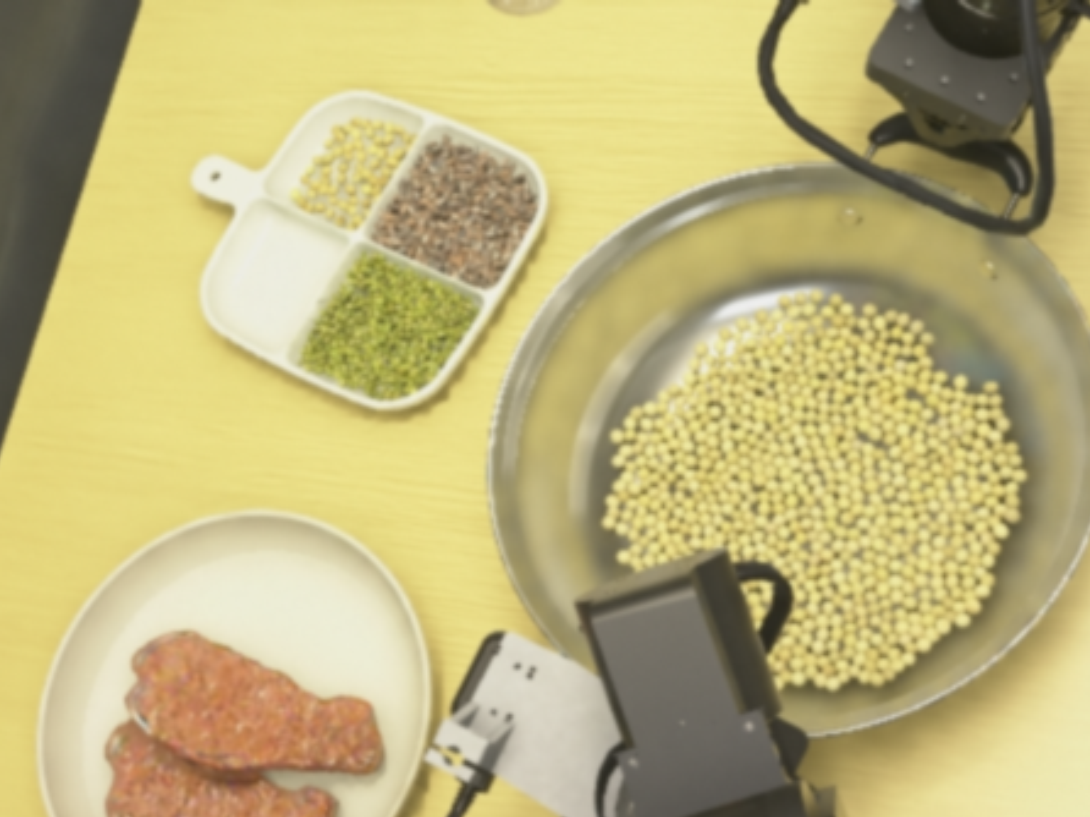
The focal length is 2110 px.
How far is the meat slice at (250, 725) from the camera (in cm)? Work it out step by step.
Actual size: about 5.7 cm
Opposite edges: (231, 775), (273, 670)
Size in pixels = sqrt((273 - 231)^2 + (775 - 670)^2) = 113 px
Distance = focal length * actual size / size in pixels = 2110 * 5.7 / 113 = 106.4 cm
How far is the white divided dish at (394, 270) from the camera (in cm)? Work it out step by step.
Actual size: about 16.5 cm
Opposite edges: (282, 368), (414, 105)
Size in pixels = sqrt((414 - 282)^2 + (368 - 105)^2) = 294 px
Distance = focal length * actual size / size in pixels = 2110 * 16.5 / 294 = 118.4 cm
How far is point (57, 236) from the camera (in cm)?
132.7
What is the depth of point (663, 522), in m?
1.02
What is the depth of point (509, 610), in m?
1.04
